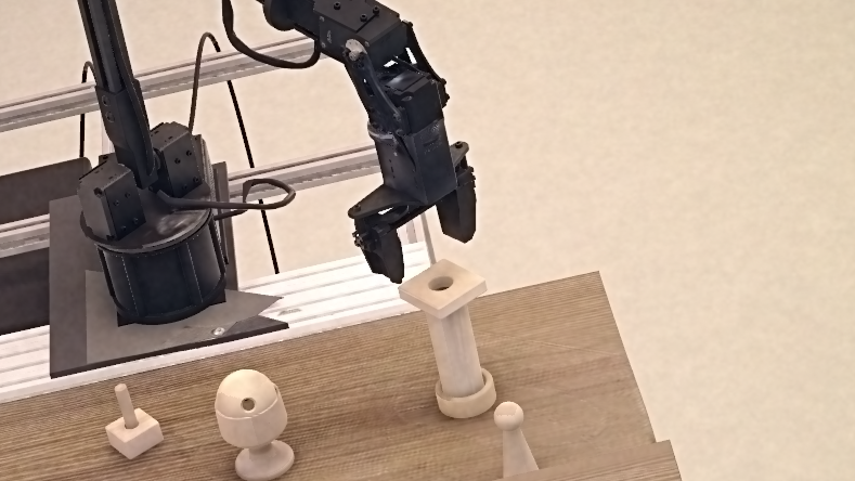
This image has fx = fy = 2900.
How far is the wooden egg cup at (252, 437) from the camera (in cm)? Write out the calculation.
Real span: about 3.9 cm
Opposite edges: (232, 444), (285, 426)
Span in pixels = sqrt((285 - 232)^2 + (444 - 426)^2) = 56 px
Distance = focal length * real span / span in pixels = 2900 * 3.9 / 56 = 202.0 cm
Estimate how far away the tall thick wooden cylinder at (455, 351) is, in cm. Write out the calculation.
Real span: about 2.9 cm
Opposite edges: (435, 356), (476, 347)
Span in pixels = sqrt((476 - 435)^2 + (356 - 347)^2) = 42 px
Distance = focal length * real span / span in pixels = 2900 * 2.9 / 42 = 200.2 cm
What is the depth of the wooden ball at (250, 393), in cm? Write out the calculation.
Real span: about 4.1 cm
Opposite edges: (217, 393), (276, 393)
Span in pixels = 276 - 217 = 59 px
Distance = focal length * real span / span in pixels = 2900 * 4.1 / 59 = 201.5 cm
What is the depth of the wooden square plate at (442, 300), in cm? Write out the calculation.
Real span: about 4.6 cm
Opposite edges: (414, 306), (470, 271)
Span in pixels = sqrt((470 - 414)^2 + (306 - 271)^2) = 66 px
Distance = focal length * real span / span in pixels = 2900 * 4.6 / 66 = 202.1 cm
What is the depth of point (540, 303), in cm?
213.6
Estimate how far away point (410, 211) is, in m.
1.953
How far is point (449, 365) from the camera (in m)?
2.025
